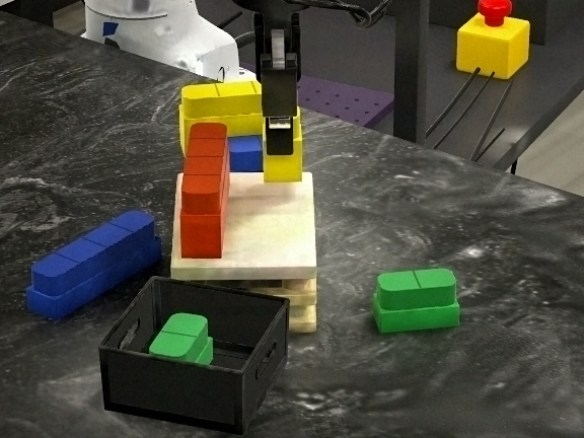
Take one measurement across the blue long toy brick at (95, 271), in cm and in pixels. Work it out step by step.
True size ≈ 4.7 cm
Edges: (77, 239), (106, 290)
Size in pixels = √((106 − 77)² + (290 − 239)²) = 59 px
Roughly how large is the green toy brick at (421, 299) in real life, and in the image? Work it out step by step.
True size ≈ 6.4 cm
Edges: (373, 304), (455, 296)
Size in pixels = √((455 − 373)² + (304 − 296)²) = 82 px
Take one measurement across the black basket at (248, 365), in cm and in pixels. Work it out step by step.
True size ≈ 14.0 cm
Edges: (103, 339), (282, 369)
Size in pixels = √((282 − 103)² + (369 − 339)²) = 181 px
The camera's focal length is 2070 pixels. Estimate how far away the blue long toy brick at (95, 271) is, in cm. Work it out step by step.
Depth = focal length × true size ÷ size in pixels = 2070 × 4.7 ÷ 59 = 164.9 cm
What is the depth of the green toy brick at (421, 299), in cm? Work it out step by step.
Depth = focal length × true size ÷ size in pixels = 2070 × 6.4 ÷ 82 = 161.6 cm
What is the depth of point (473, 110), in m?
2.405
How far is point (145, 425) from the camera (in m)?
1.481
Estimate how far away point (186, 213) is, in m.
1.562
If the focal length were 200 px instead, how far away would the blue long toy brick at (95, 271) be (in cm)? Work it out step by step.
Depth = focal length × true size ÷ size in pixels = 200 × 4.7 ÷ 59 = 15.9 cm
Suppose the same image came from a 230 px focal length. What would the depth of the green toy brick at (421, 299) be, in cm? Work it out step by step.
Depth = focal length × true size ÷ size in pixels = 230 × 6.4 ÷ 82 = 18.0 cm
